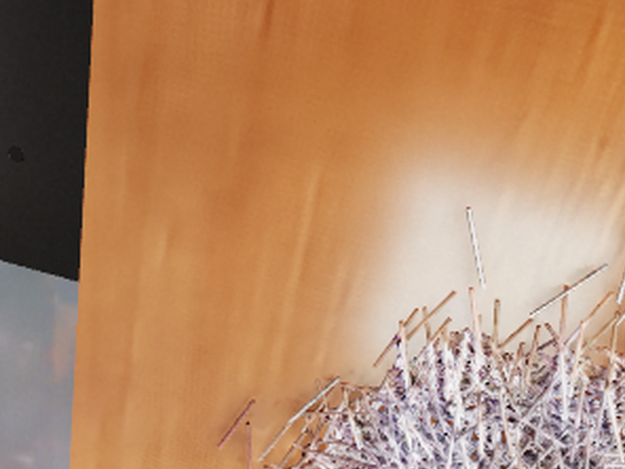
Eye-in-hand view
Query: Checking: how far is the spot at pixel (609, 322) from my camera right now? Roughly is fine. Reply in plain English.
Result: The camera is 17 cm from the spot at pixel (609, 322).
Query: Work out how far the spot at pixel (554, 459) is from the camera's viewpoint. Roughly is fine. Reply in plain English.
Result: The depth is 19 cm.
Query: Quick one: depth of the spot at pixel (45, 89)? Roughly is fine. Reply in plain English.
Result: Maybe 57 cm.
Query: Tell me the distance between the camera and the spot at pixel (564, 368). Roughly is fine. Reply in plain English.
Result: Estimated at 18 cm.
